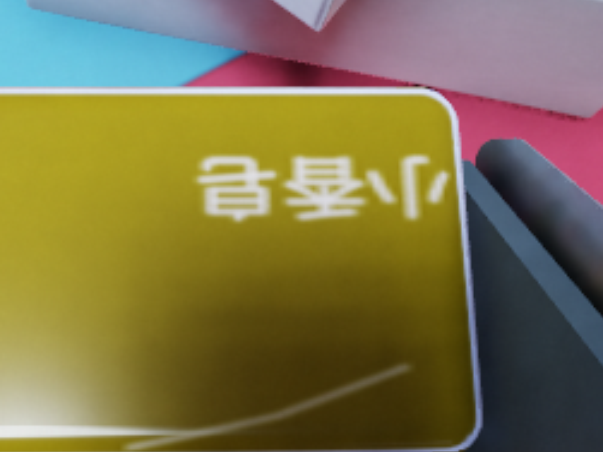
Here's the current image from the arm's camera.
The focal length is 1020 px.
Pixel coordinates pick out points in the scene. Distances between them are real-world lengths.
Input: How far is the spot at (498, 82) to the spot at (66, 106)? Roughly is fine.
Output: 4 in
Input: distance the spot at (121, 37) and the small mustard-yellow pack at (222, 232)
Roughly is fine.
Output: 3 in
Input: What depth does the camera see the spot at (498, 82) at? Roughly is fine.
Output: 6 in
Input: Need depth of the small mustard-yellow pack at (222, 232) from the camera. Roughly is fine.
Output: 3 in
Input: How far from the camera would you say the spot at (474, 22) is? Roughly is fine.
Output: 5 in
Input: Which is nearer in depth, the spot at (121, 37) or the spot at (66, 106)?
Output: The spot at (66, 106)
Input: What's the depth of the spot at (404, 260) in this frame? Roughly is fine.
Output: 3 in
